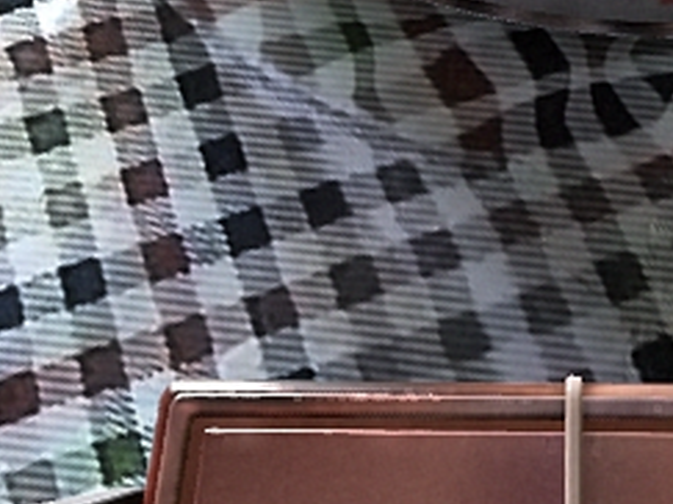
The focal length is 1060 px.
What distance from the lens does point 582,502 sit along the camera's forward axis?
0.264ft

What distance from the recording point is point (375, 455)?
3.36 inches

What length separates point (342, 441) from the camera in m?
0.086

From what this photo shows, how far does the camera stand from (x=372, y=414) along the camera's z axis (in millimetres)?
86
